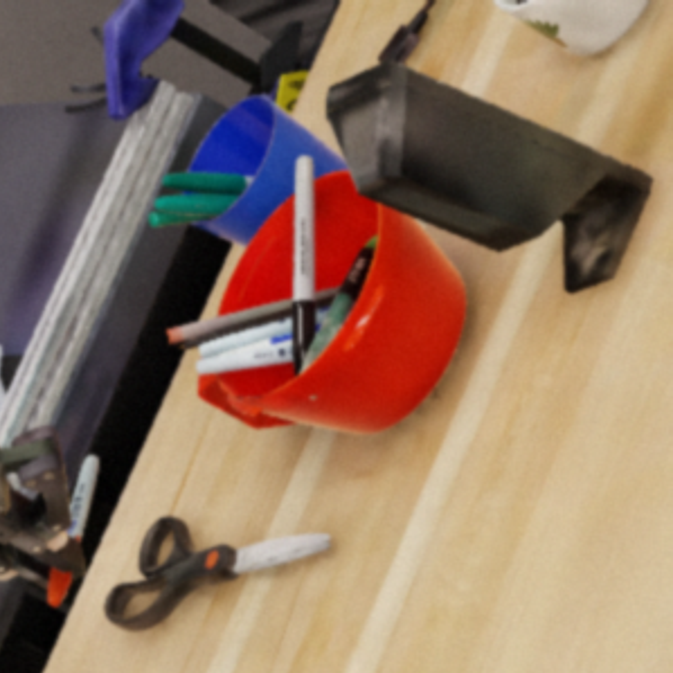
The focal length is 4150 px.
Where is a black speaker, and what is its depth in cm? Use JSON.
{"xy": [395, 120], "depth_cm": 205.7}
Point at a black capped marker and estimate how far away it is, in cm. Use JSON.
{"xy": [307, 239], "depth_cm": 223.7}
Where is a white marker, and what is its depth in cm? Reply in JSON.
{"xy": [210, 347], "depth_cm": 225.3}
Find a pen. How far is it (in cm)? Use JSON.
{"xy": [199, 329], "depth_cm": 226.3}
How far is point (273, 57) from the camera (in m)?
2.744
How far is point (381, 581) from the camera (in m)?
2.177
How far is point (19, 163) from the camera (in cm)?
288.5
